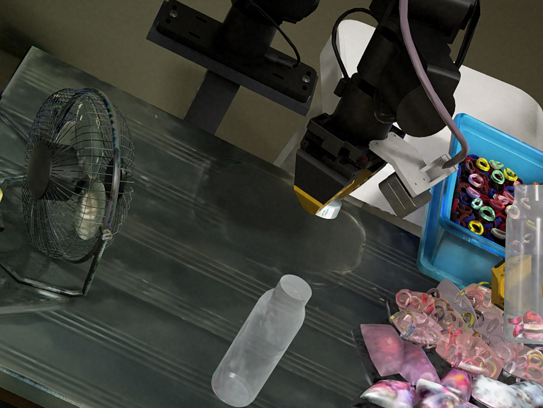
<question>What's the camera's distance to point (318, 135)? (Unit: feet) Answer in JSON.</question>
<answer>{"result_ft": 5}</answer>
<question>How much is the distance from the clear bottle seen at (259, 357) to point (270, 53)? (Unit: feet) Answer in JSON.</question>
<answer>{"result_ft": 2}</answer>
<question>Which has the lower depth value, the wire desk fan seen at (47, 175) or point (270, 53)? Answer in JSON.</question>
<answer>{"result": "wire desk fan seen at (47, 175)"}</answer>
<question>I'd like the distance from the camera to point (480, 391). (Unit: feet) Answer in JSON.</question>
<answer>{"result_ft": 5}</answer>
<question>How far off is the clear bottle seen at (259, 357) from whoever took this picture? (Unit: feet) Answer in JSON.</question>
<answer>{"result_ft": 5}</answer>
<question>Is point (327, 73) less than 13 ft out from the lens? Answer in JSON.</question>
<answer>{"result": true}</answer>
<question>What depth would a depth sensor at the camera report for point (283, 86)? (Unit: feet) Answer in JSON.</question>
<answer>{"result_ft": 6}</answer>
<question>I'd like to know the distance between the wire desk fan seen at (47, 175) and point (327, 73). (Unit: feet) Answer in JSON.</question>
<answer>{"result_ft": 2}</answer>
